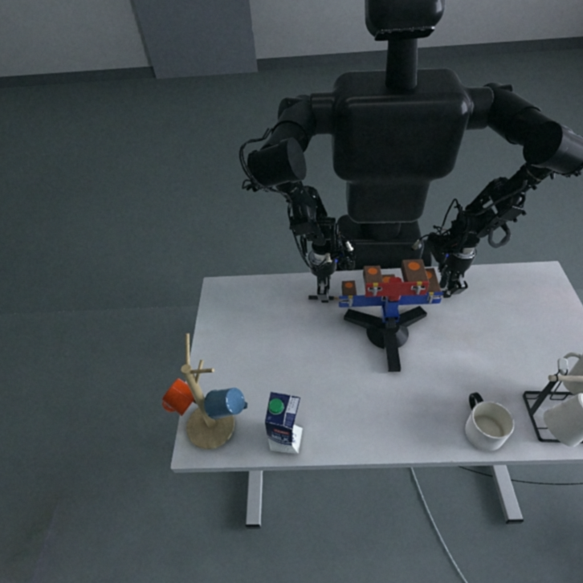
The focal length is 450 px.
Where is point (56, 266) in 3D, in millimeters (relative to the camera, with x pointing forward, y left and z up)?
(2607, 1363, 147)

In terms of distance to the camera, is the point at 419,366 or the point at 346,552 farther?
the point at 346,552

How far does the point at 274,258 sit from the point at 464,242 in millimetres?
1491

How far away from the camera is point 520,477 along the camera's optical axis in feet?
5.562

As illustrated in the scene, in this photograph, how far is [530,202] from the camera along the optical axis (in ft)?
8.861

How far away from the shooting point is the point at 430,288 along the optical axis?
1176mm

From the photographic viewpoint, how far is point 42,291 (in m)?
2.479

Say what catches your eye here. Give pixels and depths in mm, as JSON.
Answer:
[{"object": "wooden mug tree", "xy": [197, 430], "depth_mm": 1090}, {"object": "white cup", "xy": [564, 421], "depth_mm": 946}, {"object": "short bar", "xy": [397, 286], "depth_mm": 1077}, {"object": "blue cup", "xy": [232, 397], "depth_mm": 973}, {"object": "tripod", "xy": [385, 338], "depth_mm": 1202}]

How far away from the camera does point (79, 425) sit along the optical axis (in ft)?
6.390

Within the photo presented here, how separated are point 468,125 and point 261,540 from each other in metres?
1.493

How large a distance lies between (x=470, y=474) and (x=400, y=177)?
119.9cm

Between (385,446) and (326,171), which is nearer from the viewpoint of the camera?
(385,446)

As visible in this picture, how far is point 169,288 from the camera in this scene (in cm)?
243.4

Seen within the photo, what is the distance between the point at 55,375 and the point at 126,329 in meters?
0.374

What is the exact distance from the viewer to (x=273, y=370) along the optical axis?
119.9 centimetres

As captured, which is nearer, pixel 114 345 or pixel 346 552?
pixel 346 552

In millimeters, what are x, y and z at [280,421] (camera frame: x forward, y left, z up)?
(938, 23, -269)

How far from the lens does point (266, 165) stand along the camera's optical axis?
3.012 feet
